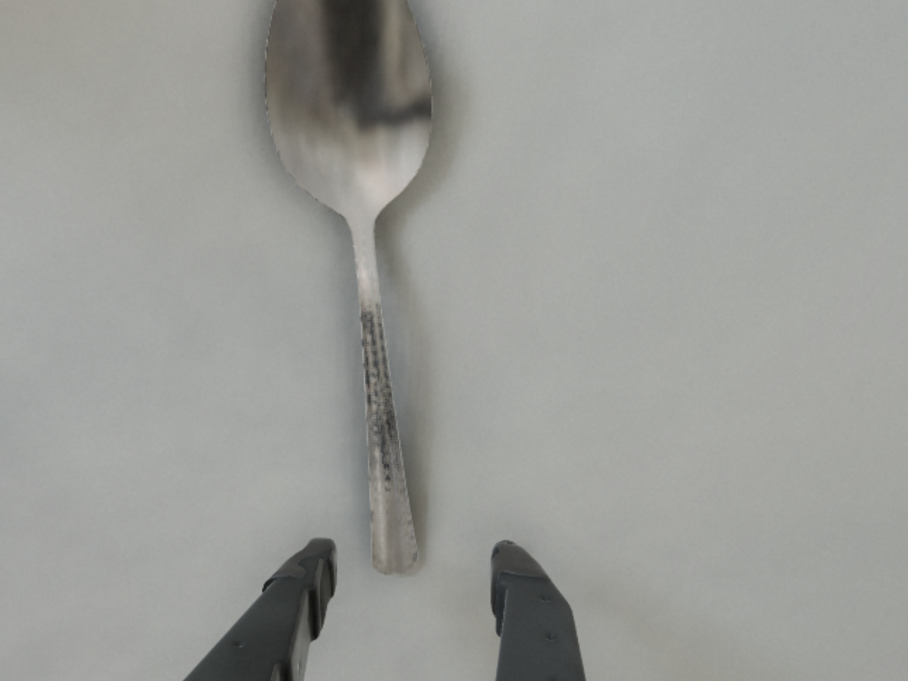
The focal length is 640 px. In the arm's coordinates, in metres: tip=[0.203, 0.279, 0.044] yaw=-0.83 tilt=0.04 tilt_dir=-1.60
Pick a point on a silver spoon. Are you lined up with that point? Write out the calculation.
Silver spoon: pixel (351, 86)
Going straight down, the gripper lands at: (394, 503)
Offset right in the picture ≈ -0.008 m
Offset up in the picture ≈ 0.097 m
Picture right, in the arm's axes = (cos(yaw), sin(yaw)) = (cos(-0.83), sin(-0.83)) = (0.675, -0.738)
Picture up, in the arm's axes = (-sin(yaw), cos(yaw)) = (0.738, 0.675)
Move = offset right × picture right + offset up × picture up = -0.008 × (0.675, -0.738) + 0.097 × (0.738, 0.675) = (0.066, 0.071) m
New position = tip + move = (0.203, 0.279) + (0.066, 0.071) = (0.269, 0.350) m
Distance to move = √(0.066² + 0.071²) = 0.097 m
Lined up (within 0.02 m)? 0.097 ≥ 0.02, so no
